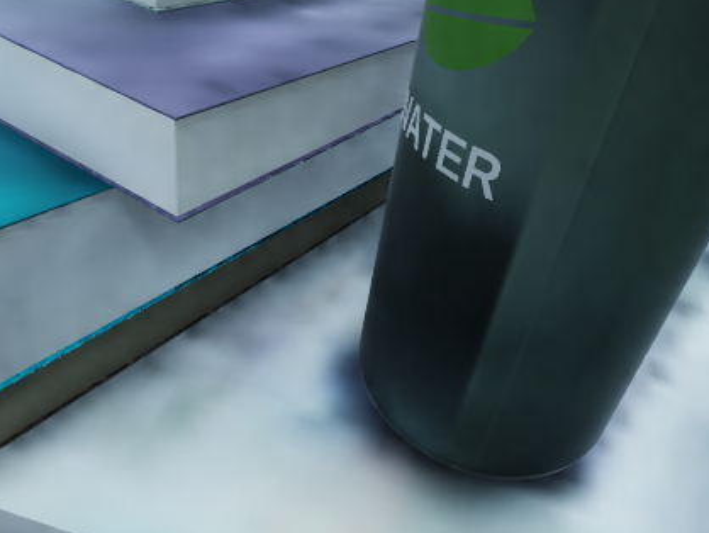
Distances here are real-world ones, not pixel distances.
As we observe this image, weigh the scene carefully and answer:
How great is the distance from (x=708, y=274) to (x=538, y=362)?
0.582 ft

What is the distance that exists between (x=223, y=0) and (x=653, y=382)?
0.183 metres

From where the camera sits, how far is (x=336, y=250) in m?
0.242

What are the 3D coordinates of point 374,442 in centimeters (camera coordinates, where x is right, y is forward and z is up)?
(0.6, 17.2, -4.9)

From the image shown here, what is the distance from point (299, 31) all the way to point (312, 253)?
0.097m

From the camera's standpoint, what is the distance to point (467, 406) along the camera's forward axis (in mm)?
148

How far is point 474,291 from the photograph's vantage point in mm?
130

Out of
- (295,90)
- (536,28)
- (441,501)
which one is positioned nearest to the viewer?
(536,28)

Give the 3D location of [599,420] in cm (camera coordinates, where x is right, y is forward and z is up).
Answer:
(6.4, 15.5, -4.0)

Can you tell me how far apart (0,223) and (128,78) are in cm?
3.5

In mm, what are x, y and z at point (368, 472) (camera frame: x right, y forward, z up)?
(4, 164, -54)

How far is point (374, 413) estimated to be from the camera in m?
0.180

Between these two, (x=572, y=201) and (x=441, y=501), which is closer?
(x=572, y=201)

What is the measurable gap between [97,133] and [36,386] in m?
0.070

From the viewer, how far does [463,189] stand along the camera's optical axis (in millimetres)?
121

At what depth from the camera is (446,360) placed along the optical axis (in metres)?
0.144

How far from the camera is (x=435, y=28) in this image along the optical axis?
118 mm

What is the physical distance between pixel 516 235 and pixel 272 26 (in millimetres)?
88

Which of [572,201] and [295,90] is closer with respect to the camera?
[572,201]

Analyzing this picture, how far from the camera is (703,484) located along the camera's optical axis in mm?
174

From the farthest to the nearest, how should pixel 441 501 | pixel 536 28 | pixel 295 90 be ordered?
pixel 441 501 > pixel 295 90 > pixel 536 28

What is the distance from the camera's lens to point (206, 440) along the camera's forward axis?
0.166 m
